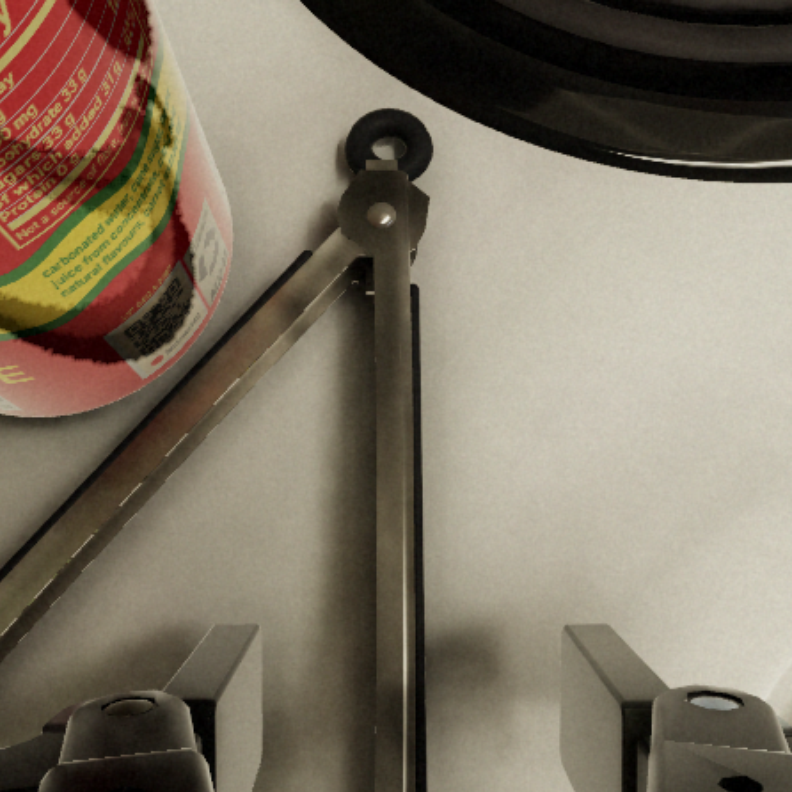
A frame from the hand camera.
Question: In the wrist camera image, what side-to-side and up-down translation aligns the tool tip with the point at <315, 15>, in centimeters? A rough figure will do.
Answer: Left 2 centimeters; up 13 centimeters.

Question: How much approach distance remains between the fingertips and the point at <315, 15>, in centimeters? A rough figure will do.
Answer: 5 centimeters.

